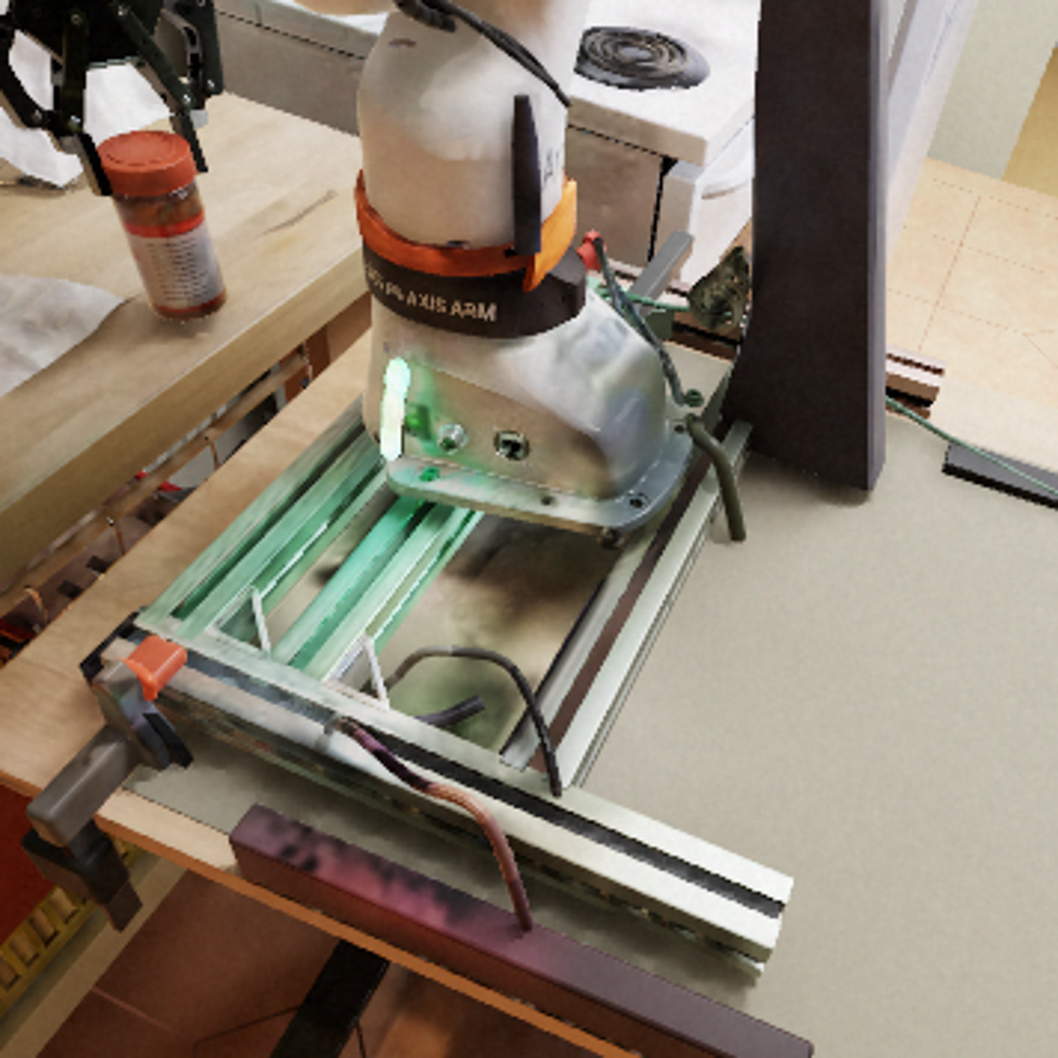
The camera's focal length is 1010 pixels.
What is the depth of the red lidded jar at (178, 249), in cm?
64.0
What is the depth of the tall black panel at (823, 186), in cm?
62.4
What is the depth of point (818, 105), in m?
0.58
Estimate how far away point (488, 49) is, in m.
0.51
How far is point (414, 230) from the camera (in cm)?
53.8
